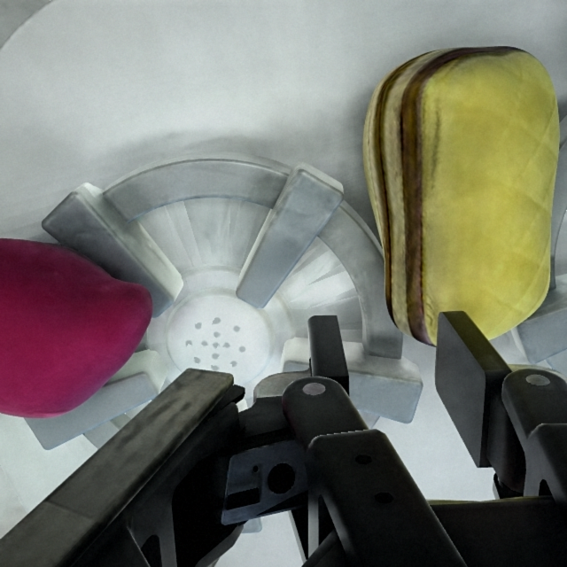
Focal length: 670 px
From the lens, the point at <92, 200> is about 21.2 cm away.
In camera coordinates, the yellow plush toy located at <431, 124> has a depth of 17.4 cm.
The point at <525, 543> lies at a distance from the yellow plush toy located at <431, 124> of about 11.4 cm.
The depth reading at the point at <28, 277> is 18.8 cm.
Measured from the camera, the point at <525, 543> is 8.8 cm away.
